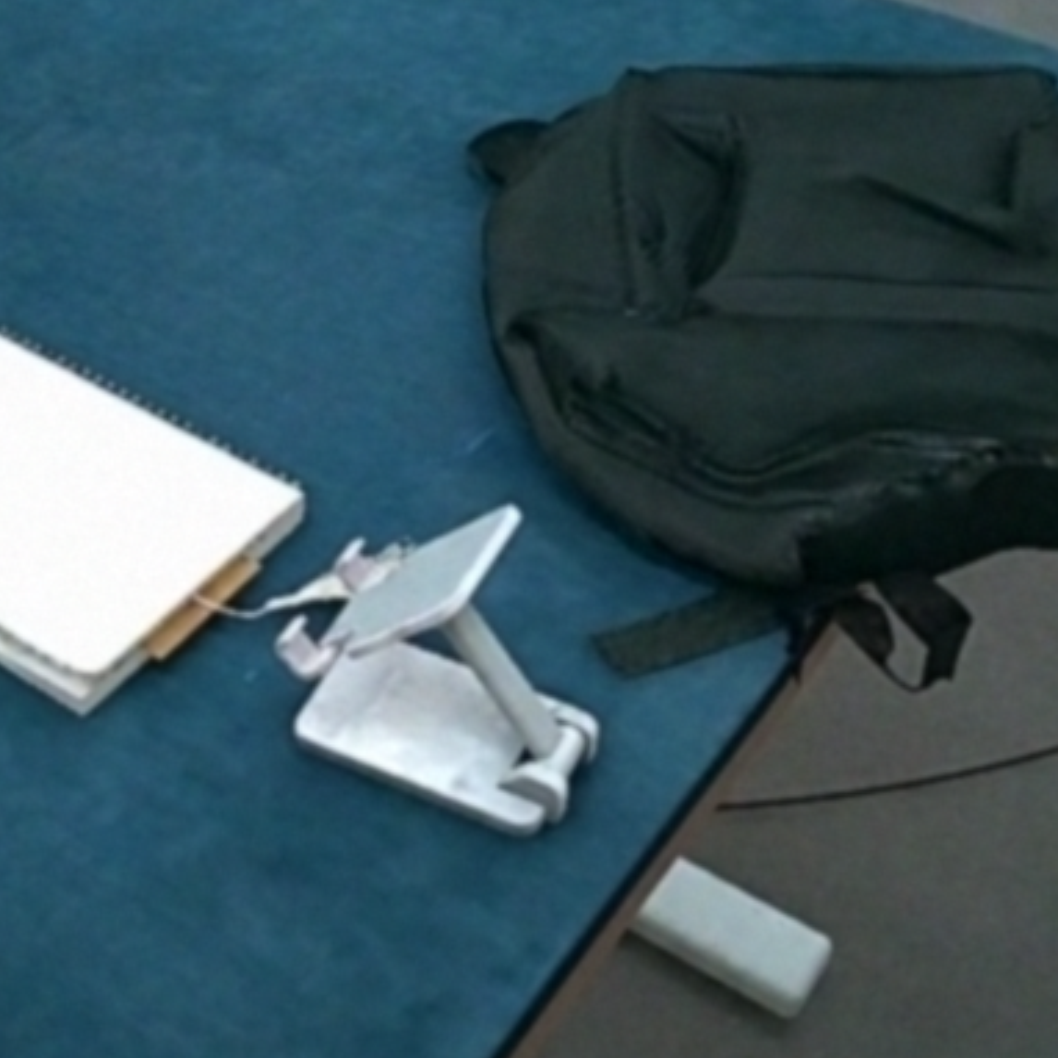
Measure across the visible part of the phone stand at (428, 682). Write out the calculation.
Actual size ≈ 10.9 cm
Opposite edges: (386, 567), (480, 822)
Size in the image = √((480 - 386)² + (822 - 567)²) = 272 px
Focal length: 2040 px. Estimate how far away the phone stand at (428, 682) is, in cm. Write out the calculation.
Distance = focal length × actual size / size in the image = 2040 × 10.9 / 272 = 81.8 cm
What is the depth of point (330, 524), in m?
0.94
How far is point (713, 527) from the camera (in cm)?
90.0
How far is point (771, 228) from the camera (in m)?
1.09
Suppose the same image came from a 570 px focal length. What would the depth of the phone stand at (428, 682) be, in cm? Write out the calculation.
Distance = focal length × actual size / size in the image = 570 × 10.9 / 272 = 22.8 cm
